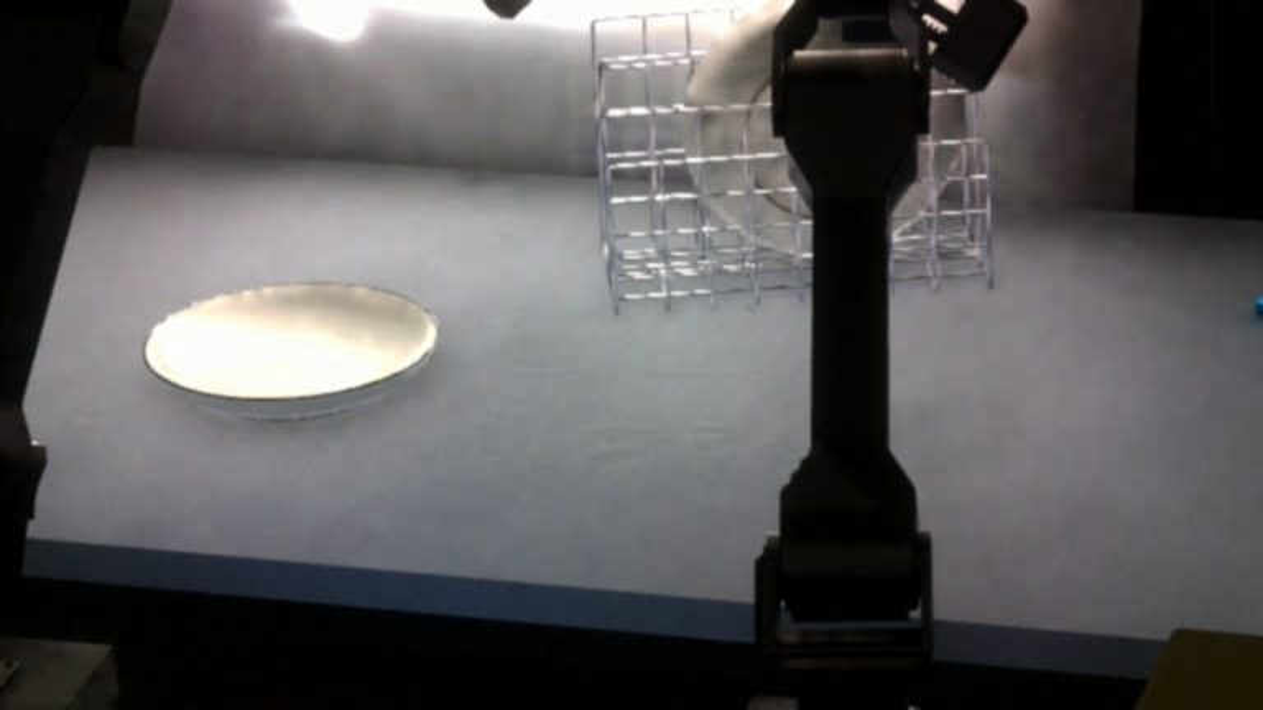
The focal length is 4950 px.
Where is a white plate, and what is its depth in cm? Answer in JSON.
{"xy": [303, 375], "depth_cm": 300.9}
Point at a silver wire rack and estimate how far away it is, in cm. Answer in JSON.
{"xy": [604, 183], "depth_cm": 313.1}
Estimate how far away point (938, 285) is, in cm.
309.1
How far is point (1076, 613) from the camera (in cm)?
267.7
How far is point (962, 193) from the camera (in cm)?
319.8
